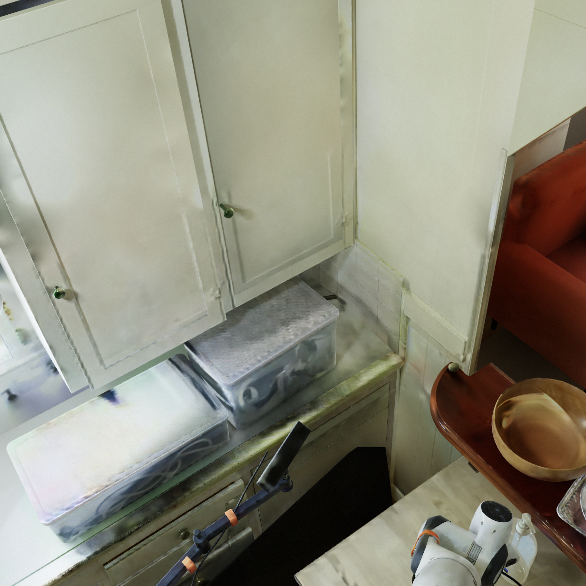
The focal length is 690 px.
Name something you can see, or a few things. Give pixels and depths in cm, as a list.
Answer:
- large wooden bowl (540, 425): 183.3 cm
- flat storage box (120, 433): 197.4 cm

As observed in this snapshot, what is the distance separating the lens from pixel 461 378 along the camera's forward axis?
6.493ft

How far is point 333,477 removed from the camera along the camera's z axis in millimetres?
2433

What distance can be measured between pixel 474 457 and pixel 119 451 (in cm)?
97.2

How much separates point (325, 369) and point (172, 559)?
0.754 metres

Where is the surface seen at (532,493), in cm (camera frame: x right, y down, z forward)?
(59.6, 50.0, 171.5)

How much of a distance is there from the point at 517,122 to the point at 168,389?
1.248 metres

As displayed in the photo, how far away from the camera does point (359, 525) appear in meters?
2.690

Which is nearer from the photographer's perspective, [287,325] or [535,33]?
[535,33]

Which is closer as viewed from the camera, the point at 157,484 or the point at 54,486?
the point at 54,486

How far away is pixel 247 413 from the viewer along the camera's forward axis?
207.8 cm

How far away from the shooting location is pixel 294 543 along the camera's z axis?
2410 millimetres

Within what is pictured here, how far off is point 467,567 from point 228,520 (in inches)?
20.54

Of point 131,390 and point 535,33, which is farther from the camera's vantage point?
point 131,390

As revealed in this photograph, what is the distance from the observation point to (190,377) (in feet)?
6.906

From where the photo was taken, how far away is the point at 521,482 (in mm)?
1739

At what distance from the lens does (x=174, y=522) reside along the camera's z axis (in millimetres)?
2016

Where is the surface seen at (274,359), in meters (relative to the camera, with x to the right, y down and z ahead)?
(-0.053, 0.195, 2.010)
